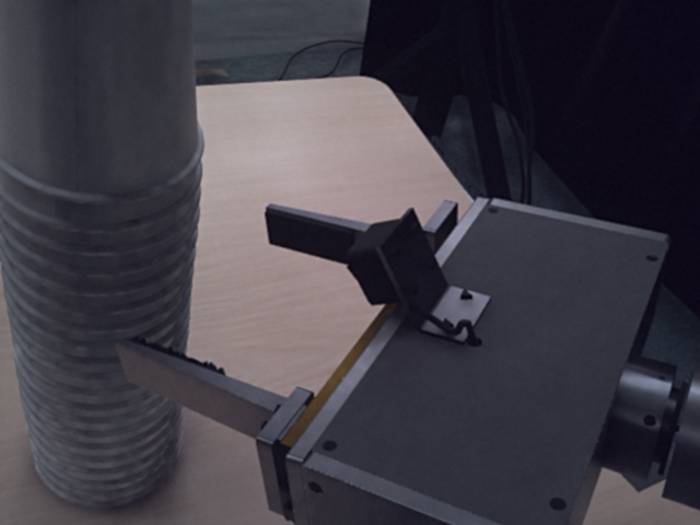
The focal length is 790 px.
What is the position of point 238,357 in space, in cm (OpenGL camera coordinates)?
(-7.8, -6.6, -55.4)

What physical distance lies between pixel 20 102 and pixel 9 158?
0.028 meters

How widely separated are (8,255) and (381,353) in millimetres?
172

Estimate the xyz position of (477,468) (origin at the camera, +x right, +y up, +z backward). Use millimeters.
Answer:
(37, -60, -231)

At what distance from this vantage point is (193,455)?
49.2 centimetres

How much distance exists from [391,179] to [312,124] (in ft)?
0.346

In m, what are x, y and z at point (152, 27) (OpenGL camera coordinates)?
(-0.068, 0.080, -0.270)

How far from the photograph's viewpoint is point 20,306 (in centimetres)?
35.0

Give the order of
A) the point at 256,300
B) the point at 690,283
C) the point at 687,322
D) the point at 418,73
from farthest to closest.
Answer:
the point at 418,73
the point at 687,322
the point at 690,283
the point at 256,300

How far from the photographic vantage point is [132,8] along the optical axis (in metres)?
0.261

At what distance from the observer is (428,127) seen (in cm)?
207.0

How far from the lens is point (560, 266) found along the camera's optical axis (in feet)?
1.007

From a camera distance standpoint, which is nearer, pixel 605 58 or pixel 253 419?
pixel 253 419

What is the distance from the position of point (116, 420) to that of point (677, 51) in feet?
4.842

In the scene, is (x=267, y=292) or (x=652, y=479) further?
(x=267, y=292)

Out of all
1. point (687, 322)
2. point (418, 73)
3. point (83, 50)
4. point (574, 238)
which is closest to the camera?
point (83, 50)

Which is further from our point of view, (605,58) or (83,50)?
(605,58)

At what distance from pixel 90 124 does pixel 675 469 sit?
0.227 m

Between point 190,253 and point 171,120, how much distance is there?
7.9 cm

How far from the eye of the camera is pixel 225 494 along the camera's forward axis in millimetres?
477

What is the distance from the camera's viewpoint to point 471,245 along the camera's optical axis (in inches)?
12.67

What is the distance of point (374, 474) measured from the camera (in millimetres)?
232

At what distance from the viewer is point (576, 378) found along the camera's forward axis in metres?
0.258
